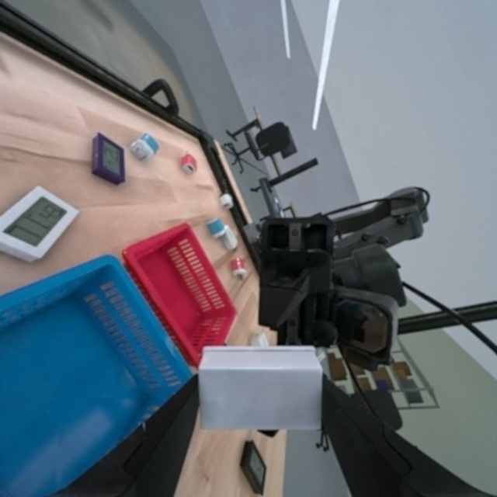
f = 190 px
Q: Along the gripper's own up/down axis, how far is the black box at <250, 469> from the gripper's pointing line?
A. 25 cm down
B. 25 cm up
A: A
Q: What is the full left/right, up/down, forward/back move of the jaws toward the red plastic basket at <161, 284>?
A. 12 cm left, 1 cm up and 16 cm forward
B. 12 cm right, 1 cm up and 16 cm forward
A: A
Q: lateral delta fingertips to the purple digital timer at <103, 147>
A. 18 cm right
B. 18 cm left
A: B
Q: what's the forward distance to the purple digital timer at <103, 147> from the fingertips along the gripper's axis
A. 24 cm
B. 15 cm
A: B
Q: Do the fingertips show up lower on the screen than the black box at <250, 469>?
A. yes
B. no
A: B
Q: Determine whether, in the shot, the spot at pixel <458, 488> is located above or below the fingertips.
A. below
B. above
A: A
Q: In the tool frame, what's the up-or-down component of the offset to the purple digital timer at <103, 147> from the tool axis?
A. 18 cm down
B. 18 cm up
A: B
